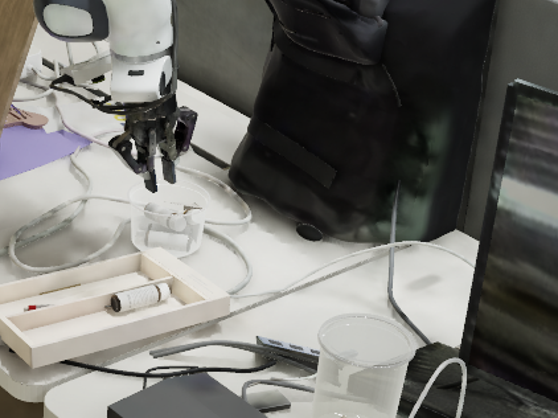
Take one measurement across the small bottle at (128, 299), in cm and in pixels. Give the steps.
Physical size ≈ 6.5 cm
Opposite edges: (111, 304), (159, 292)
Size in pixels = sqrt((159 - 111)^2 + (304 - 292)^2) = 49 px
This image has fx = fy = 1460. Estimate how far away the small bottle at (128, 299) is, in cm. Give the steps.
Distance = focal length * physical size / size in pixels = 1460 * 6.5 / 49 = 193.7 cm
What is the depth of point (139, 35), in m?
1.88
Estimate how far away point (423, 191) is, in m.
2.10
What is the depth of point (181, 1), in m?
2.62
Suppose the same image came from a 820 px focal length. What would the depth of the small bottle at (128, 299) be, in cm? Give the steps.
Distance = focal length * physical size / size in pixels = 820 * 6.5 / 49 = 108.8 cm
